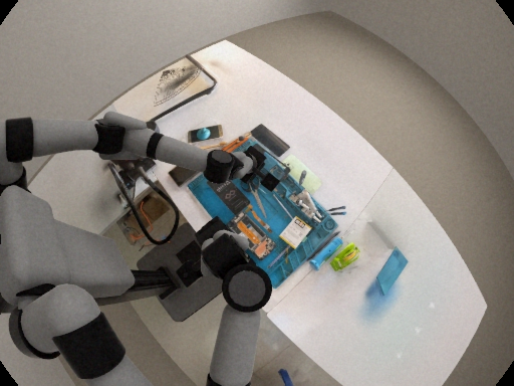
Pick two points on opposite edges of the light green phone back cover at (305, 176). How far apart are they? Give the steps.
Real size ≈ 16.3 cm
Opposite edges: (285, 158), (318, 188)
Apparent size = √((318 - 285)² + (188 - 158)²) = 45 px
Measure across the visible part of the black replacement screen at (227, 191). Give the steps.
Real size ≈ 6.9 cm
Opposite edges: (220, 199), (235, 185)
Apparent size = √((235 - 220)² + (199 - 185)²) = 21 px
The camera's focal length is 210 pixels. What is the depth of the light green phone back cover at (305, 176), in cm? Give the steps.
Distance from the camera = focal length × real size / apparent size = 210 × 16.3 / 45 = 76.1 cm
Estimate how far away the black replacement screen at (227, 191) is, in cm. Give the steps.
Distance from the camera = focal length × real size / apparent size = 210 × 6.9 / 21 = 69.0 cm
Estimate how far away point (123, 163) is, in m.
0.62
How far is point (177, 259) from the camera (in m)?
1.16
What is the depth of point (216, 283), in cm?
112.0
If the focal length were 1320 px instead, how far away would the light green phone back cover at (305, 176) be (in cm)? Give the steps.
Distance from the camera = focal length × real size / apparent size = 1320 × 16.3 / 45 = 478.1 cm
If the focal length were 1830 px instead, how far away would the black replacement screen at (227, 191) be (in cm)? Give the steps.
Distance from the camera = focal length × real size / apparent size = 1830 × 6.9 / 21 = 601.3 cm
